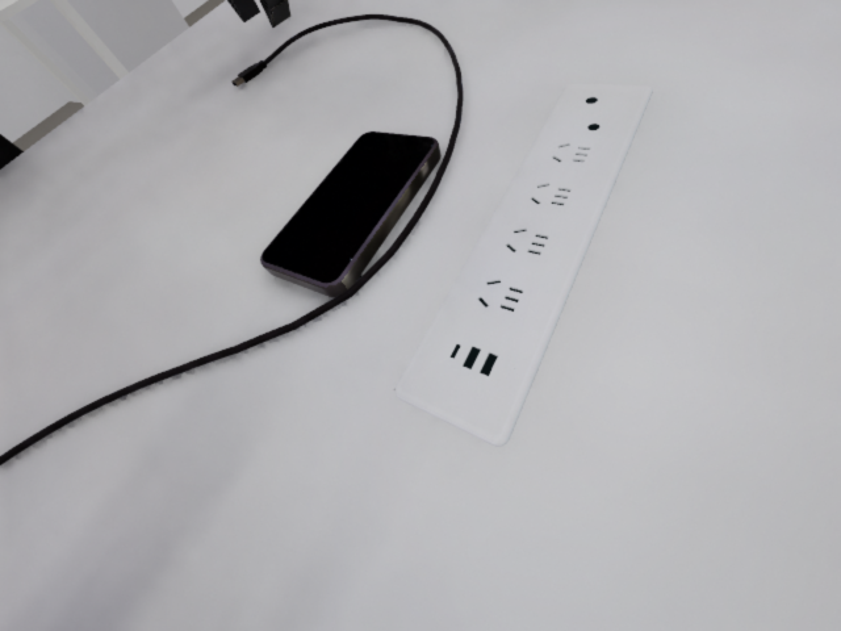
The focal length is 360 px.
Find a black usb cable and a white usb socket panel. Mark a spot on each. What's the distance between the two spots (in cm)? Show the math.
Black usb cable: pixel (57, 426), depth ≈ 23.7 cm
White usb socket panel: pixel (484, 392), depth ≈ 17.9 cm
Gap in the image plane ≈ 27.4 cm
Depth gap = 23.7 − 17.9 = 5.8 cm
Total distance = √(gap in the image plane² + depth gap²) = √(27.4² + 5.8²) = 28.0 cm
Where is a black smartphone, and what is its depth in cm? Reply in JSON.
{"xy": [347, 203], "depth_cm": 26.5}
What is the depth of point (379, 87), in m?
0.375
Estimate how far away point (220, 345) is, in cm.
24.4
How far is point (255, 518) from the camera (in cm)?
17.9
